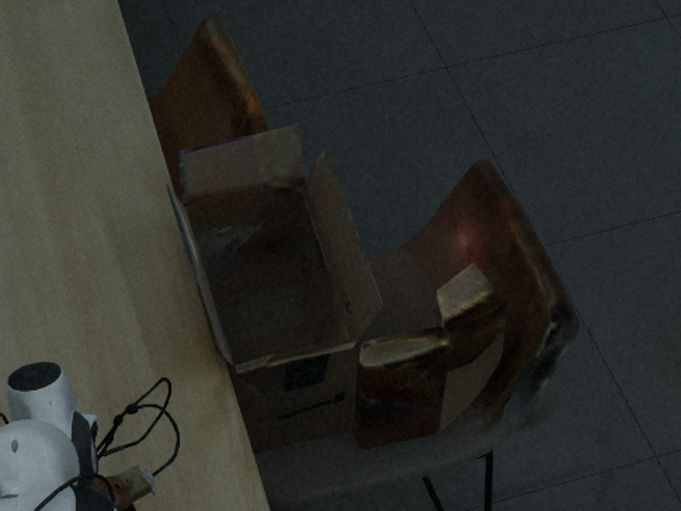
The real-world distance between the package @ (x=381, y=412) and pixel (x=28, y=479) is approximately 1.09 meters.
The Euclidean distance from pixel (x=475, y=423) to the cardboard box @ (x=270, y=247) measures 0.46 meters.
The camera is separated from pixel (x=472, y=305) by 3.07 meters.
